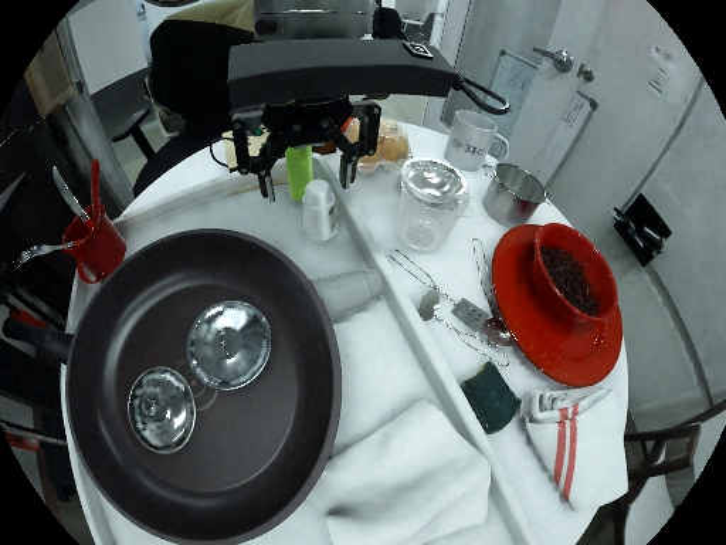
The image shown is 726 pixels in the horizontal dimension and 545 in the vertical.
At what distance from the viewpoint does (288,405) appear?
0.736 feet

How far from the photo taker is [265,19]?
4.32 inches

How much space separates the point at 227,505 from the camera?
15.6cm

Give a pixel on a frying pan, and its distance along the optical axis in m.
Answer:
(207, 497), 0.160 m

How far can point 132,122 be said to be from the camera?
27.59 inches

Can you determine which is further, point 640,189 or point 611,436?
point 640,189

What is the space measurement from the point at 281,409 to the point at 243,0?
1.389m

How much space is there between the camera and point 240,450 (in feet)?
0.636

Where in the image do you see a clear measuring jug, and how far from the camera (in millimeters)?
[423, 189], 339 millimeters

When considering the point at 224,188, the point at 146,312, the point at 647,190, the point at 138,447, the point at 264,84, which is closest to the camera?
the point at 264,84

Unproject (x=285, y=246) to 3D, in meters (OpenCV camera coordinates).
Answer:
(-0.097, -0.033, 0.329)

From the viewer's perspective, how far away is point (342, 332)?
10.76 inches

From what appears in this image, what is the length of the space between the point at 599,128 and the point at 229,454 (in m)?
1.431

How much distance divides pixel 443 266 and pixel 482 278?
57mm

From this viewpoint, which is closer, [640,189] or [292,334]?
[292,334]

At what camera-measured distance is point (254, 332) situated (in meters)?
0.257

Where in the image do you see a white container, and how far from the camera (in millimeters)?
(316, 230), 323 millimeters

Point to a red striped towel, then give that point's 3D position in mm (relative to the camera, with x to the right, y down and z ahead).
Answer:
(589, 469), at (243, 211, 162)

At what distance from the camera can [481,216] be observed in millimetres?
397

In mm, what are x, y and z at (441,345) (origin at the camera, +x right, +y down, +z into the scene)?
(85, 79, 278)

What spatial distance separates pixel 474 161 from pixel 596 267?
0.931 feet
